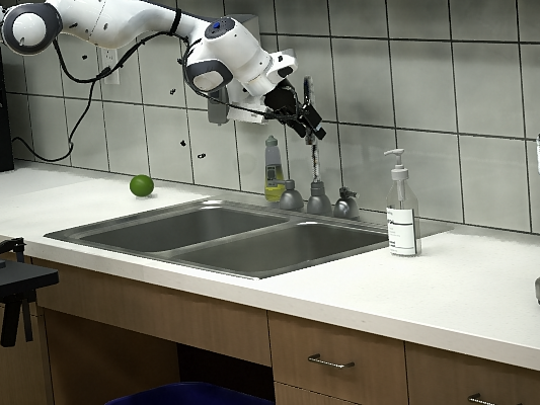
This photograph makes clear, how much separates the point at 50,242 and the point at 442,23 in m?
1.033

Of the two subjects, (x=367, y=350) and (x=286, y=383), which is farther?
(x=286, y=383)

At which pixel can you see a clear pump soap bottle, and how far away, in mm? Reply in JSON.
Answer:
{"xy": [403, 237], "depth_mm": 3772}

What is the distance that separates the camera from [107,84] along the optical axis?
5.079 m

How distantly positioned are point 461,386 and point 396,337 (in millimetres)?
151

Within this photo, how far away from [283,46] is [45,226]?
2.355 ft

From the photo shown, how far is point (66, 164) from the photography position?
17.494 feet

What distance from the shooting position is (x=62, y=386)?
4462 mm

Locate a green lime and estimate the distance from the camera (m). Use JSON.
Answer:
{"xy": [145, 189], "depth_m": 4.701}

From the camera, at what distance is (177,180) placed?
489.4 cm

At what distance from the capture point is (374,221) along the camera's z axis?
13.597ft

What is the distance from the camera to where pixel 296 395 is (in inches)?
143.10

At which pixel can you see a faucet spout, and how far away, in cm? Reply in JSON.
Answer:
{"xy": [316, 178], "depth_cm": 429.1}

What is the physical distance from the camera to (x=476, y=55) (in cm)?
392.0

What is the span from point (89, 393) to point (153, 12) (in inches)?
40.87

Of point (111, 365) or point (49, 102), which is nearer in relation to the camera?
point (111, 365)

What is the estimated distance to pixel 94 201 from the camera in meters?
4.725

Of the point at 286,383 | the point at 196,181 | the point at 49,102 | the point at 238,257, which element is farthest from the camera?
the point at 49,102

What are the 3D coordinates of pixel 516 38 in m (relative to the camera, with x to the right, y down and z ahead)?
(0.508, -0.337, 3.819)

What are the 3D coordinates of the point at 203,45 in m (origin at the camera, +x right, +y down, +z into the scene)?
(-0.142, -0.334, 3.926)
